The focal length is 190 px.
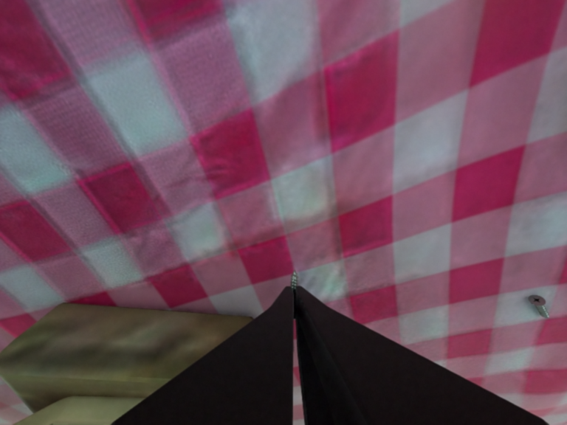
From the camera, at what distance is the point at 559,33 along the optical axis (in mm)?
66

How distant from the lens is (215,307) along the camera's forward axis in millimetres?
124

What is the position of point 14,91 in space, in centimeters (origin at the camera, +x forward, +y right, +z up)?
(7.2, -10.4, 4.7)

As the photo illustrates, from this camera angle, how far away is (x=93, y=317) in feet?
0.370

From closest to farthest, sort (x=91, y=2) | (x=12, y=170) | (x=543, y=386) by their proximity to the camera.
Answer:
(x=91, y=2)
(x=12, y=170)
(x=543, y=386)

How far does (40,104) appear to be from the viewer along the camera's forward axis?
0.244 ft

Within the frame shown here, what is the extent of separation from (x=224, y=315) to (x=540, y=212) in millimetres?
185

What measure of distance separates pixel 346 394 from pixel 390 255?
0.098 metres

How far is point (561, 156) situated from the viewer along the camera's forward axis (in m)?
0.084

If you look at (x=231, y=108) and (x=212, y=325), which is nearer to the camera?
(x=231, y=108)

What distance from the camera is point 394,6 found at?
0.207 ft

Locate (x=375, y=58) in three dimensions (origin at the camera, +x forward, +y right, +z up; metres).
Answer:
(0.069, 0.034, 0.057)

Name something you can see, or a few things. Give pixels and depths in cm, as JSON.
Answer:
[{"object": "silver screw", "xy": [534, 299], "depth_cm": 11.6}]

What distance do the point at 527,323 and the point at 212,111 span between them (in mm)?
237

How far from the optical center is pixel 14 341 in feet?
0.321

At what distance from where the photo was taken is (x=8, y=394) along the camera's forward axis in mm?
166

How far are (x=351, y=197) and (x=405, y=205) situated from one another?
1.11 inches

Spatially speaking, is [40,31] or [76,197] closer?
[40,31]
